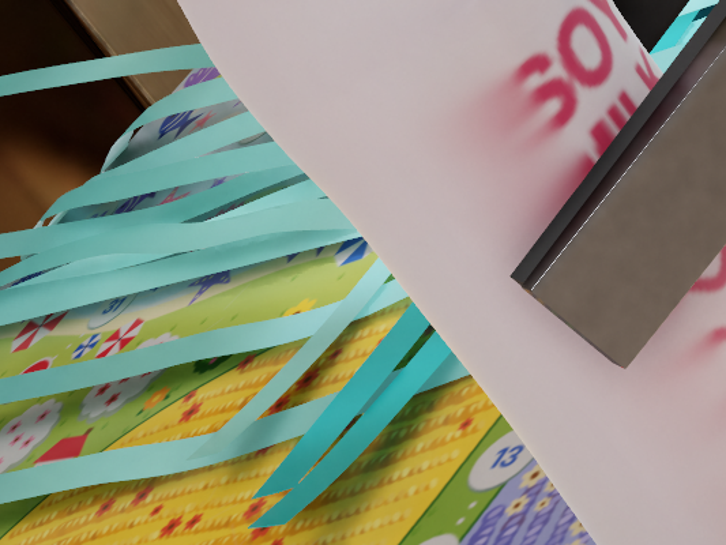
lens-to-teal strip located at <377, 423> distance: 26.7 in.
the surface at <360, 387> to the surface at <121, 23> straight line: 18.3 in.
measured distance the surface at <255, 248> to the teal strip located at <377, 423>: 7.1 in.
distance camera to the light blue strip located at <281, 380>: 29.4 in.
